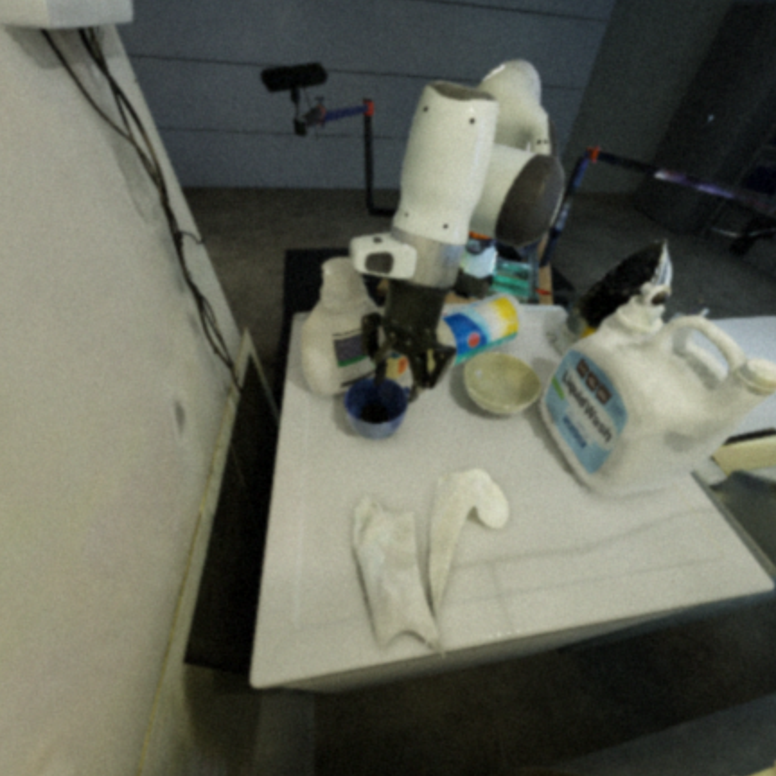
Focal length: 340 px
**Question:** Which of the large white jug near [638, 432] or the blue cup near [352, 399] is the shorter distance from the camera?
**Answer:** the large white jug

**Question:** How much is the width of the bowl near [493, 392] in inches?
**Answer:** 5.4 in

**Question:** Q: distance between the large white jug near [638, 432] and the crumpled white cloth near [457, 507] in inches?
**Answer:** 9.9 in

